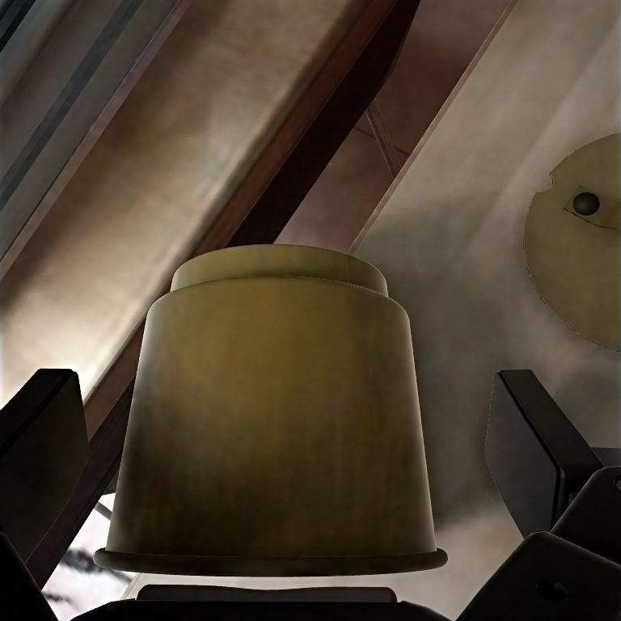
Work out how far the spot at (312, 333) is from the camera's viewpoint.
[A] 7.0 centimeters
[B] 11.3 centimeters
[C] 4.3 centimeters
-> [B] 11.3 centimeters
Depth-wise, how much farther is the spot at (297, 343) than the spot at (254, 601)?
[A] 8.0 centimeters
[B] 2.2 centimeters
[C] 15.2 centimeters
[D] 4.2 centimeters
-> [D] 4.2 centimeters
What's the distance from my viewpoint to the olive brown cup @ (241, 477)?
[A] 2.1 centimeters
[B] 10.3 centimeters
[C] 4.7 centimeters
-> [B] 10.3 centimeters
distance from camera to the spot at (548, 517)?
[A] 20.8 centimeters
[B] 10.0 centimeters
[C] 14.4 centimeters
-> [B] 10.0 centimeters
Is the spot at (226, 389) set back farther from the camera than the spot at (541, 258)?
[A] No
[B] Yes
-> [A] No
Is the spot at (365, 372) less than 15 centimeters away from where the picture was taken?
[A] No
[B] Yes
-> [B] Yes
